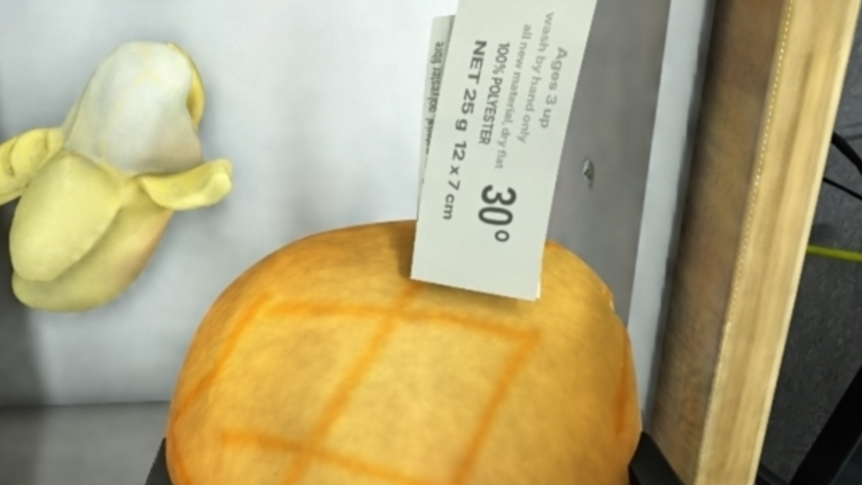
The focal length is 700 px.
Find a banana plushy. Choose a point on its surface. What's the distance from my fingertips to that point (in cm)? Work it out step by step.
Where the fingertips would meet: at (401, 454), depth ~ 12.7 cm
Banana plushy: at (78, 193), depth ~ 24.1 cm
Forward = object depth - fingertip depth = 24.1 - 12.7 = 11.4 cm
Right of the fingertips ~ -10.0 cm
Down from the fingertips ~ -4.5 cm
Distance = sqrt(forward**2 + right**2 + down**2) = sqrt(11.4**2 + (-10.0)**2 + (-4.5)**2) = 15.8 cm
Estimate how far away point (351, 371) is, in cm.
10.2
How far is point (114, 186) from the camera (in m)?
0.250
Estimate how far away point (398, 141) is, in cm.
30.3
